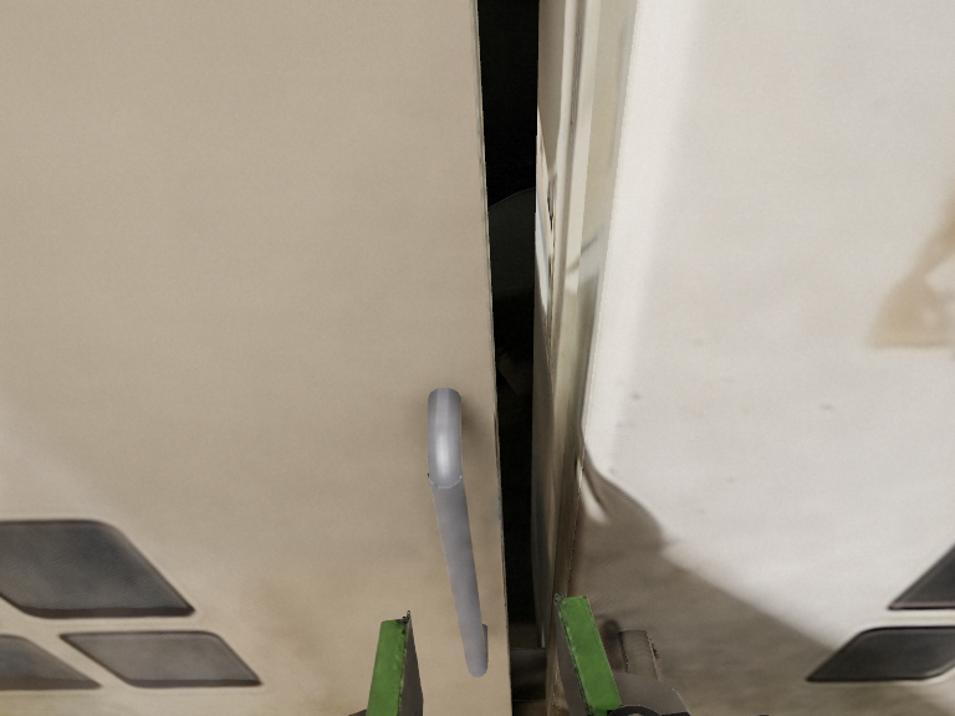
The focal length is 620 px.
Question: how far ahead of the gripper tips is the spot at (856, 512) along its axis
I need it in inches.
Answer: 3.4

Question: What distance separates the spot at (20, 516) from the camera, in inches?
Answer: 9.4

Question: How far must the end effector move forward until its tips are level with the spot at (468, 558), in inches?
Answer: 2.4

Question: Quick one: is the spot at (20, 516) leftward of the tool tip?
Answer: Yes

Question: Is the spot at (856, 512) sitting left or right of the fingertips?
Answer: right

Question: How far left or right of the fingertips is the spot at (468, 558), in inches?
Answer: left: 0.1

